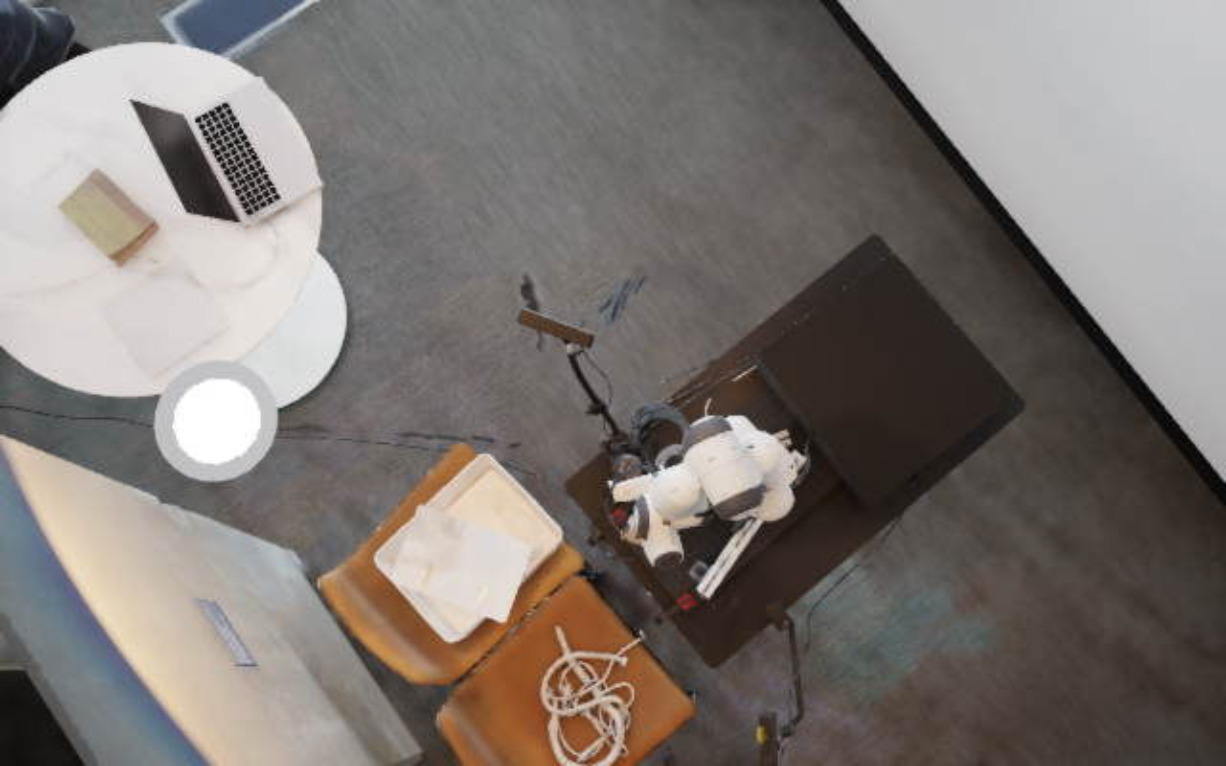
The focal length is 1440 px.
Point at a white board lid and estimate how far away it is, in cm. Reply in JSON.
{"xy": [481, 558], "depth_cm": 344.4}
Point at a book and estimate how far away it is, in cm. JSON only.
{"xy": [110, 202], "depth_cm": 341.4}
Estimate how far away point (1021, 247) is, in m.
4.50
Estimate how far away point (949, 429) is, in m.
3.55
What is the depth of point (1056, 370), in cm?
445.6
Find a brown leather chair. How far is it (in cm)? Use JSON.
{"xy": [476, 734], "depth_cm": 340.2}
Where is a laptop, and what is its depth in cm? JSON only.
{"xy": [200, 161], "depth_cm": 341.5}
